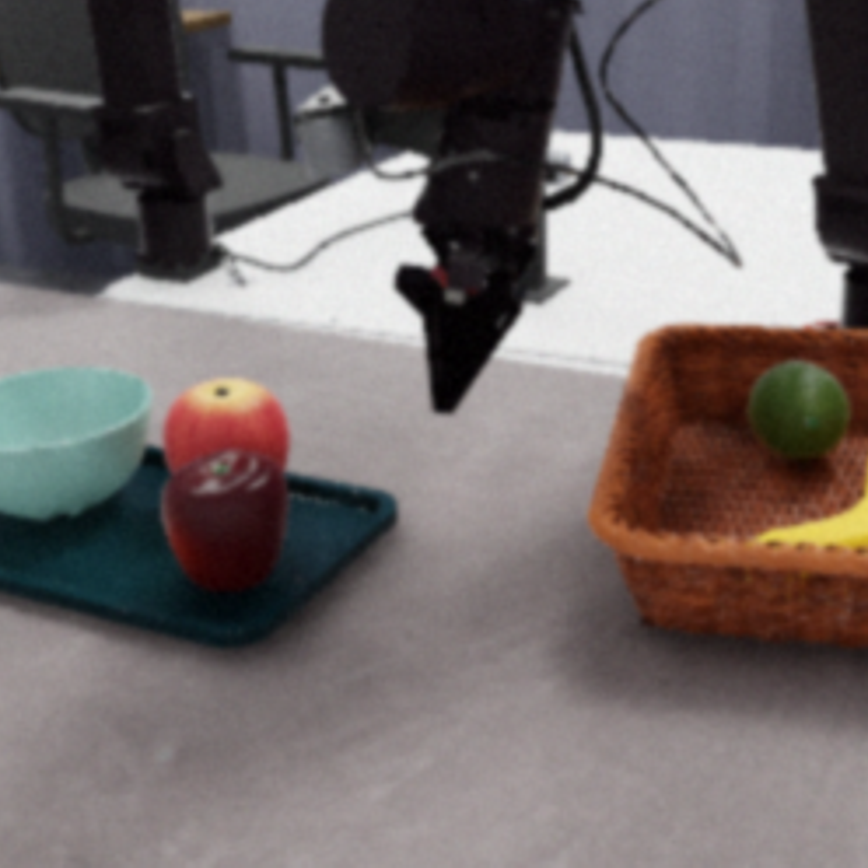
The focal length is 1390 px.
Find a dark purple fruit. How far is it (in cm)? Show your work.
Pixel: (211, 523)
Opposite edges: (224, 452), (224, 591)
Size in pixels = 591 − 452 = 139 px
Physical size ≈ 6.9 cm
Distance from the camera = focal length × physical size ÷ size in pixels = 1390 × 6.9 ÷ 139 = 69.0 cm
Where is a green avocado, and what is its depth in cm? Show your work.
Pixel: (799, 397)
Opposite edges: (749, 409), (849, 409)
Size in pixels = 849 − 749 = 100 px
Physical size ≈ 5.6 cm
Distance from the camera = focal length × physical size ÷ size in pixels = 1390 × 5.6 ÷ 100 = 77.8 cm
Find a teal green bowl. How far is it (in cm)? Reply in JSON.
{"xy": [99, 446], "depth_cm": 74.5}
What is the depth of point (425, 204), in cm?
66.9
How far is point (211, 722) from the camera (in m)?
0.605
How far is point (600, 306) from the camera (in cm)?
111.3
